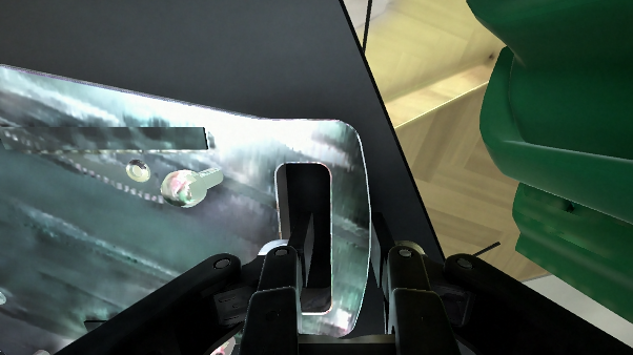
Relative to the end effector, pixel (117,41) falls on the left.
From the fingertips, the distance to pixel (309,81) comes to 79 millimeters.
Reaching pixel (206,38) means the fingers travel 64 millimeters left, 96 millimeters up and 6 millimeters forward.
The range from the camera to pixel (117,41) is 102 millimeters.
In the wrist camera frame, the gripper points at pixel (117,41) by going up.
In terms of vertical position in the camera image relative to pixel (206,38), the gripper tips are further down.
